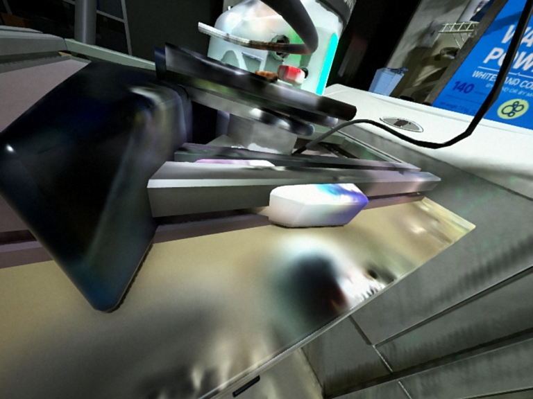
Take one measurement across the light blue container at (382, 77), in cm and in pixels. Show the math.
Actual size ≈ 8.0 cm
Opposite edges: (374, 74), (396, 84)
Size in pixels = √((396 - 374)² + (84 - 74)²) = 24 px
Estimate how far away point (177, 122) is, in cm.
7.4
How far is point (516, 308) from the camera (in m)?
0.25
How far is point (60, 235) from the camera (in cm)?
3.0
